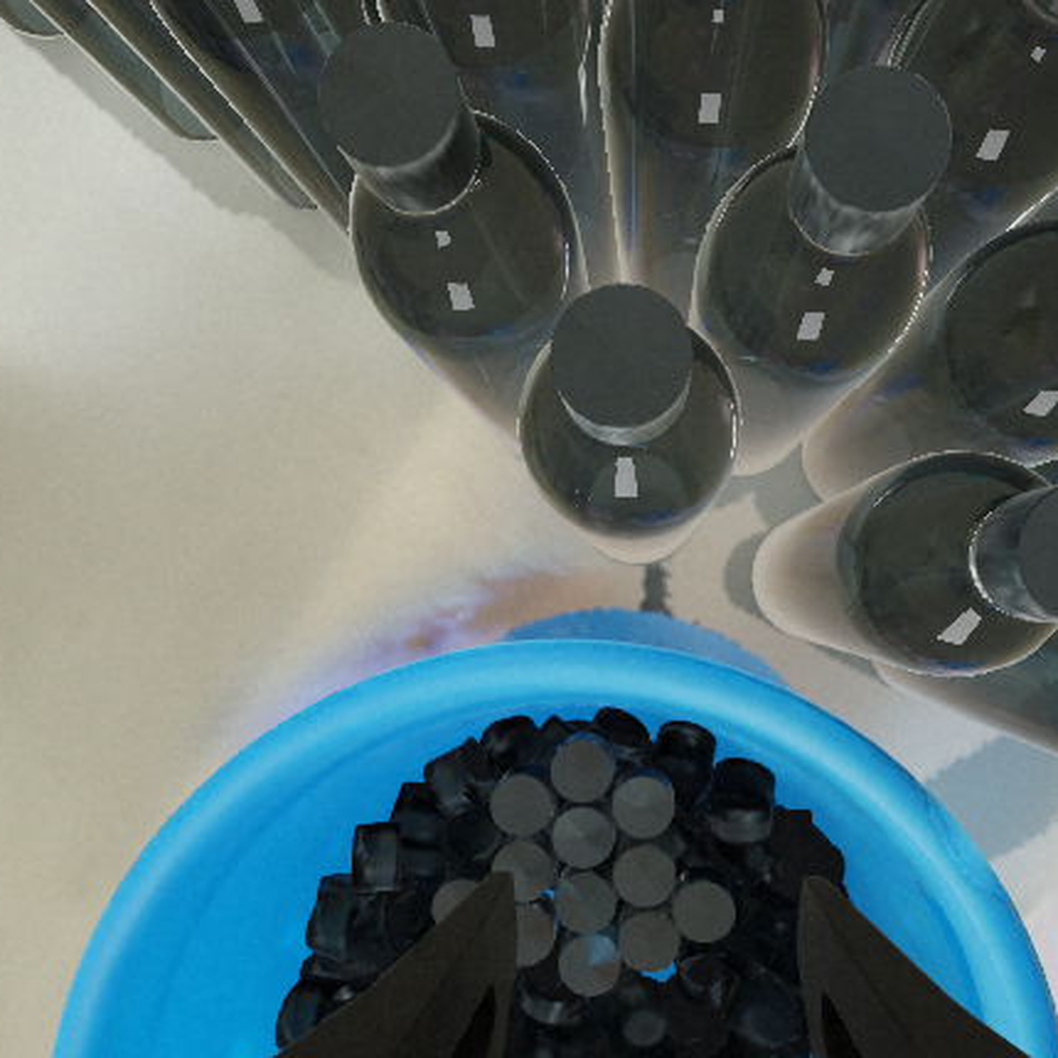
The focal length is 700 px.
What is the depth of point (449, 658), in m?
0.225
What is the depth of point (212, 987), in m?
0.270
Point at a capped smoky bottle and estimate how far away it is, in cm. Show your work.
Location: (859, 596)
Edges: (899, 465), (910, 671)
Span in the image = √((910 − 899)² + (671 − 465)²) = 206 px
Physical span ≈ 5.6 cm
Distance = focal length × physical span ÷ span in the image = 700 × 5.6 ÷ 206 = 19.0 cm
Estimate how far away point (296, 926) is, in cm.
31.7
